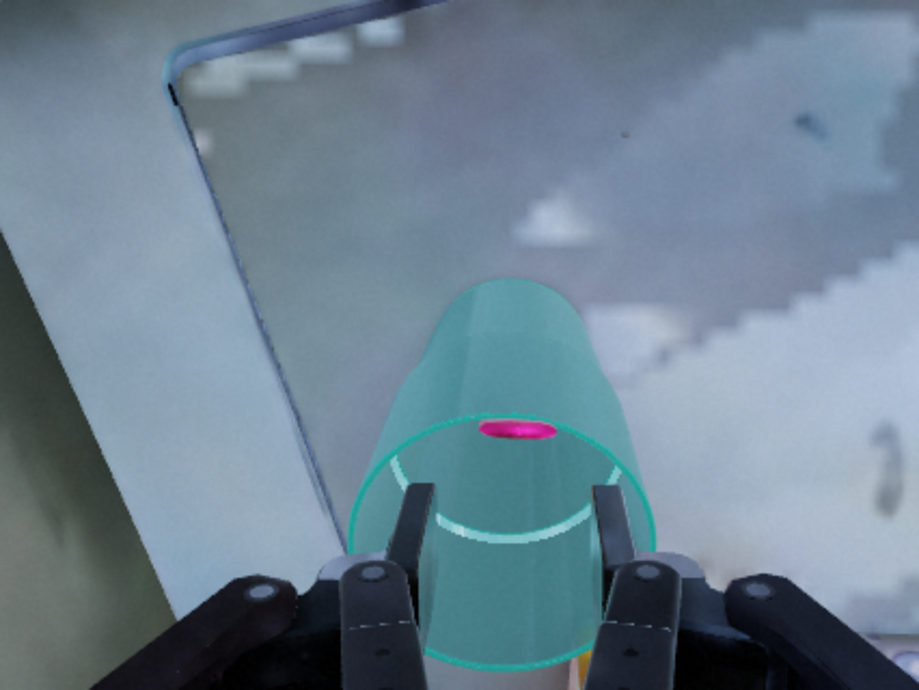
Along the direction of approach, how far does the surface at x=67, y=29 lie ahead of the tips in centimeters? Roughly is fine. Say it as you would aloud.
seventeen centimetres

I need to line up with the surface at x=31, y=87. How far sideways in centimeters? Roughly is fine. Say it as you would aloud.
eighteen centimetres left

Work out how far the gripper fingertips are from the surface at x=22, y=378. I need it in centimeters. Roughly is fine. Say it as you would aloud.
thirty-seven centimetres

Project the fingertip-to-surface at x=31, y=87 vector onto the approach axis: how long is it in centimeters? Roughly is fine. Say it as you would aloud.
seventeen centimetres

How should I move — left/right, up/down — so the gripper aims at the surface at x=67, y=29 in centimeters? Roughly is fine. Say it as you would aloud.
sixteen centimetres left, then eleven centimetres up

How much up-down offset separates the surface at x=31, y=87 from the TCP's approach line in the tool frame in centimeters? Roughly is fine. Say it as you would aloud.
nine centimetres up

